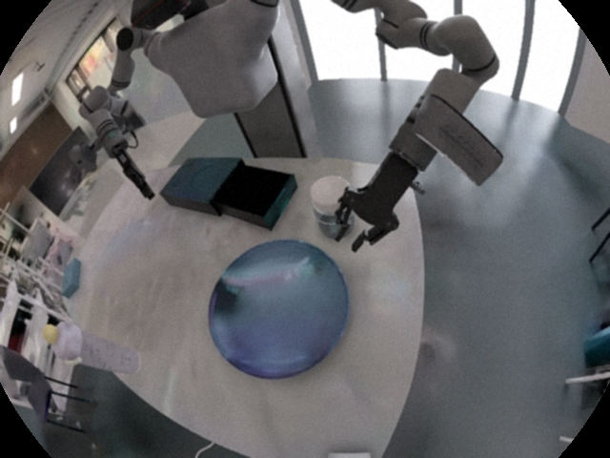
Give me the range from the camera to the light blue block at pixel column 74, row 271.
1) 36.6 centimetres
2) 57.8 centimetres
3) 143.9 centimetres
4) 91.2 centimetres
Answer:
2
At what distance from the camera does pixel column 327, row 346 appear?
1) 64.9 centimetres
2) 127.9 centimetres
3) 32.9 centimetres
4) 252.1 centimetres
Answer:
3
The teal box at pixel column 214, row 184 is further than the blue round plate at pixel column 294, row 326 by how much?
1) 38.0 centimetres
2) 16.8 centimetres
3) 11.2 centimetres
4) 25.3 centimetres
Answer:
2
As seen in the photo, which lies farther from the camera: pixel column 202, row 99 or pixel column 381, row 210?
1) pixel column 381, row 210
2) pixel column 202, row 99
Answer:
2
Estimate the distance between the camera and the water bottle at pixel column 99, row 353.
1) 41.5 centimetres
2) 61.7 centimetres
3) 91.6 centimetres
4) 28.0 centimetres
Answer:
4
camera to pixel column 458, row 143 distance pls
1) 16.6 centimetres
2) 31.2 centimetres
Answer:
1
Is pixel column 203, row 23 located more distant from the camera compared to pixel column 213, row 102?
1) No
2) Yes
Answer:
1
